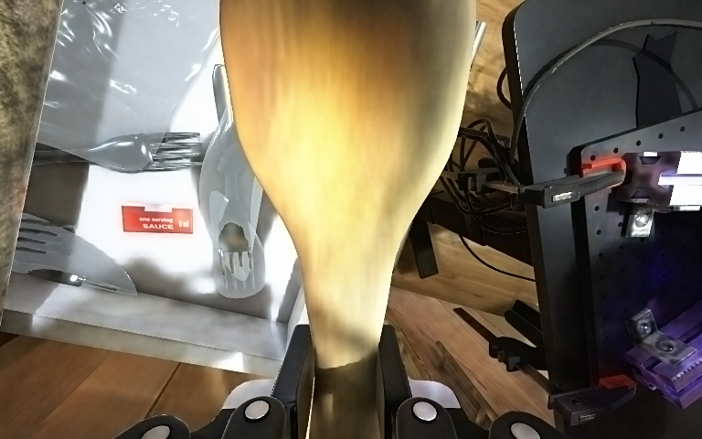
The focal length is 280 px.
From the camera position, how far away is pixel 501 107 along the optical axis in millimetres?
1027

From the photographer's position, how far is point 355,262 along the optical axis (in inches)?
3.35

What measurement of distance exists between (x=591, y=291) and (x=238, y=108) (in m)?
0.38

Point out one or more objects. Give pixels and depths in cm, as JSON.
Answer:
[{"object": "red sachet", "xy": [159, 219], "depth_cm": 23.0}, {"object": "grey cord", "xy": [613, 29], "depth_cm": 23.6}]

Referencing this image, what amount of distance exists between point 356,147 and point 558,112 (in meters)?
0.28

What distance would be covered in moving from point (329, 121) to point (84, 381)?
401mm

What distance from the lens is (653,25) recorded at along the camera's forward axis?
23.7 centimetres

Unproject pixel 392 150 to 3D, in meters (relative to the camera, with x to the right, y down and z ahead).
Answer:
(0.013, -0.022, 0.089)

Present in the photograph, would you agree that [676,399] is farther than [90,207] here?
Yes

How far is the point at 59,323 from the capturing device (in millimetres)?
189

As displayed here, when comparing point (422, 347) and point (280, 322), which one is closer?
point (280, 322)

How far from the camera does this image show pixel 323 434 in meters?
0.09

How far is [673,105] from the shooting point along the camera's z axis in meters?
0.28

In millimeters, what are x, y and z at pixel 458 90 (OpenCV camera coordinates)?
(30, -36, 79)

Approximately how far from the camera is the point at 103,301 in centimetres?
21.9

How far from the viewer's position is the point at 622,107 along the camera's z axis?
278 millimetres

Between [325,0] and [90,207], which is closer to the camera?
[325,0]
